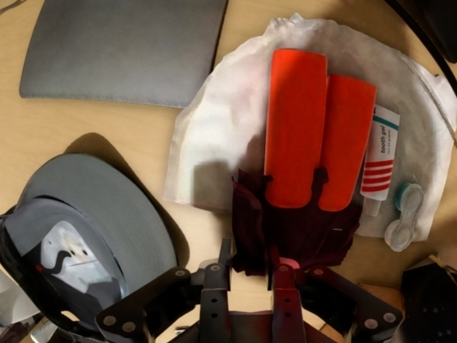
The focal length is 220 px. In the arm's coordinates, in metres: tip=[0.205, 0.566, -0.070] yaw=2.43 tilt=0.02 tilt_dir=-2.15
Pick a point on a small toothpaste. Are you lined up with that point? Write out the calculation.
Small toothpaste: pixel (384, 121)
Going straight down, the gripper lands at: (248, 235)
Gap right in the image ≈ 0.114 m
Gap up in the image ≈ 0.097 m
Image right, in the arm's axes = (cos(yaw), sin(yaw)) = (cos(2.43), sin(2.43)) = (-0.757, 0.653)
Image up, in the arm's axes = (-sin(yaw), cos(yaw)) = (-0.653, -0.757)
Move = gap right × image right + gap up × image up = 0.114 × (-0.757, 0.653) + 0.097 × (-0.653, -0.757) = (-0.150, 0.001) m
New position = tip + move = (0.205, 0.566) + (-0.150, 0.001) = (0.055, 0.567) m
Length of the move = √((-0.150)² + 0.001²) = 0.150 m
Lined up (within 0.02 m)? 0.150 ≥ 0.02, so no
